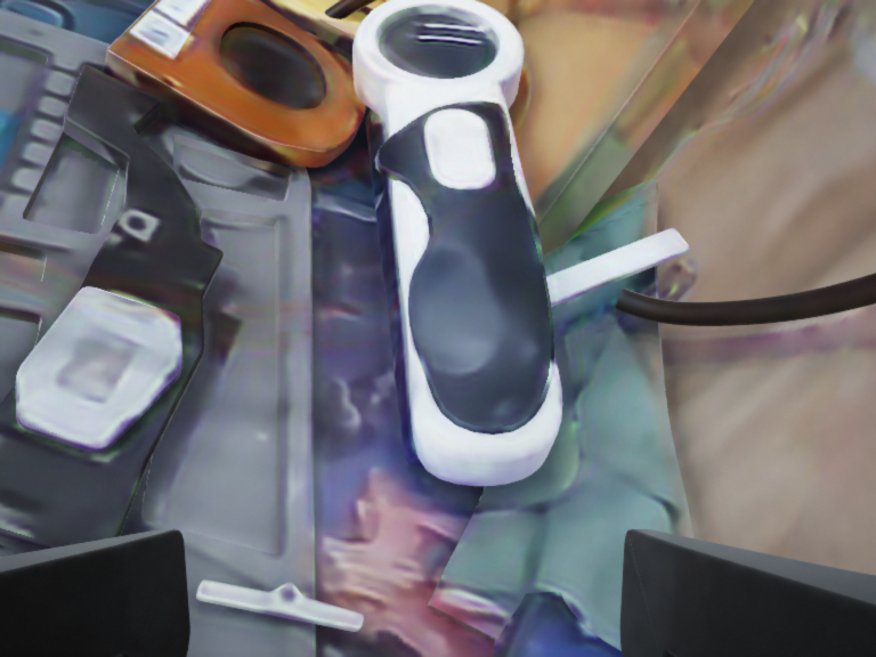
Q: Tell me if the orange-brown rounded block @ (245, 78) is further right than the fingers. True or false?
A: False
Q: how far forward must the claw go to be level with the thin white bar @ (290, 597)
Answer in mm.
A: I'd say 32 millimeters.
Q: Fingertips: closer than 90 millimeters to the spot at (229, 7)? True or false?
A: False
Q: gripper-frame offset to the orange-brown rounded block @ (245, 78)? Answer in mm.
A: You'd move 46 millimeters left, 72 millimeters up and 120 millimeters forward.
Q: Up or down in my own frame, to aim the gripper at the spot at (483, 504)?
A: In gripper coordinates, the vertical direction toward the spot at (483, 504) is down.
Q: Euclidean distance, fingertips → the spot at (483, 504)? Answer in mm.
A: 71 millimeters.
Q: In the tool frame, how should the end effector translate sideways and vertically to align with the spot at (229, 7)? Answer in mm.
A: To center the spot at (229, 7) on the tool axis, the gripper moves 53 millimeters left and 93 millimeters up.
